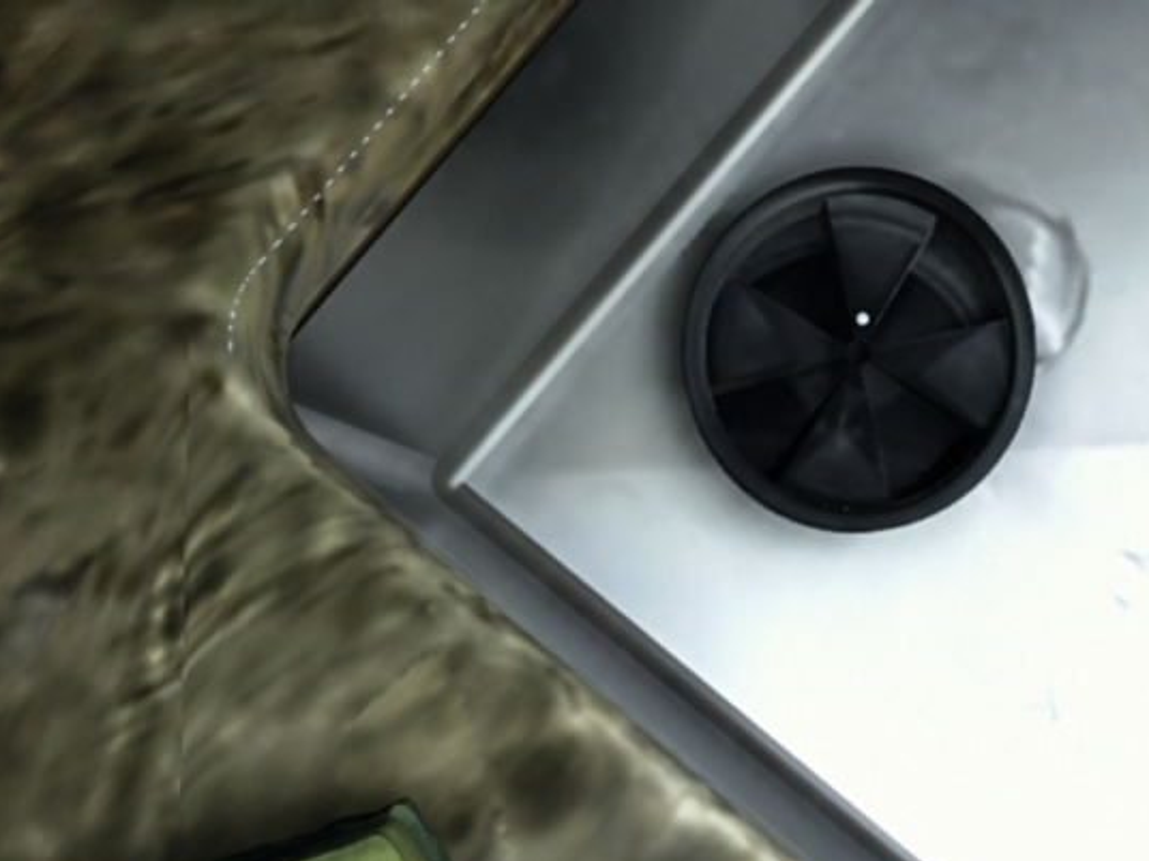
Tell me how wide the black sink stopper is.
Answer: 84 millimeters.
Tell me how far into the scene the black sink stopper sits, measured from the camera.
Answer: 345 millimeters.
